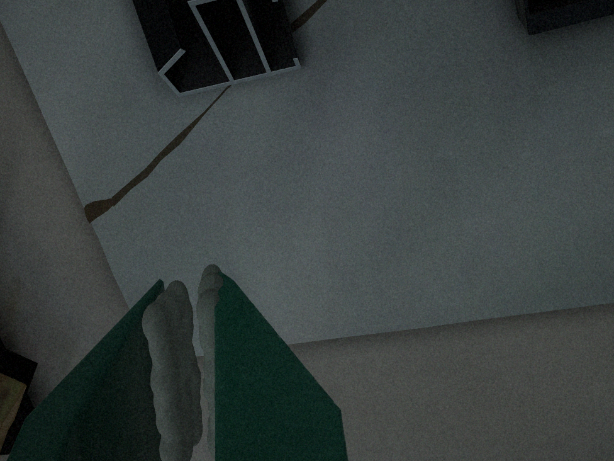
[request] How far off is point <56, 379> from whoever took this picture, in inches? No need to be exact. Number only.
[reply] 10
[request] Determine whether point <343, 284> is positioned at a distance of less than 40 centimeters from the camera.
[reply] yes
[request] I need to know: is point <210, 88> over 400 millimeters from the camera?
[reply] no
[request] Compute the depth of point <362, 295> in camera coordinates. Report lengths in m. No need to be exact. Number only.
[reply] 0.21
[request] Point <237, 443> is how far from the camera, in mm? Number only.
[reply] 97
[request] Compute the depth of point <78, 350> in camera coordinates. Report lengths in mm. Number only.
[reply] 256
